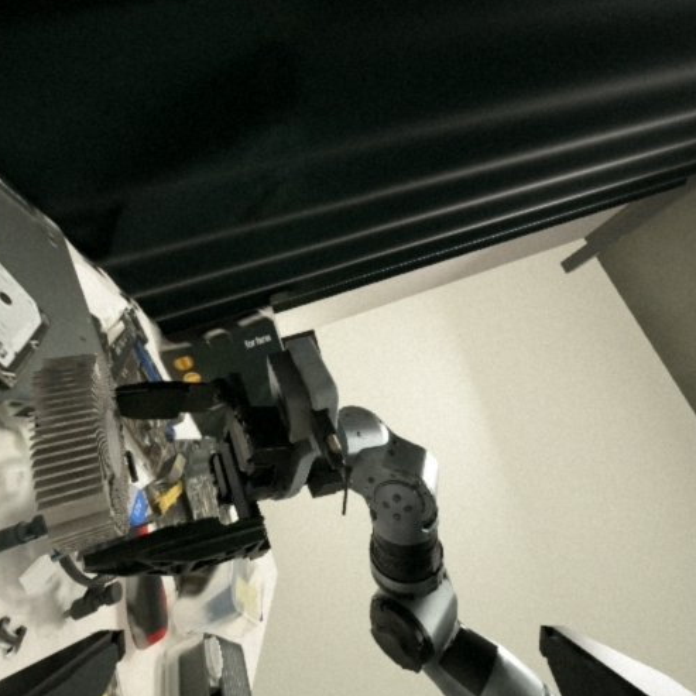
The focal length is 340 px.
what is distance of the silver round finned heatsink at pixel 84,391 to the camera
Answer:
0.13m
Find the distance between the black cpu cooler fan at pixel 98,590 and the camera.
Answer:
0.25m
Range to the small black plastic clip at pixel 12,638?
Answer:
0.20m
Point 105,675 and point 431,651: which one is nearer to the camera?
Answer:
point 105,675
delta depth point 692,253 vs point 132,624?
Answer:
1.01m
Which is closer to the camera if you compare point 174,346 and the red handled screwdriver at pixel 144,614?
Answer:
the red handled screwdriver at pixel 144,614
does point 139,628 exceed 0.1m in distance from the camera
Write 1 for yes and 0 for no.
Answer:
1
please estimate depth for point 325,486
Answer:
0.23m
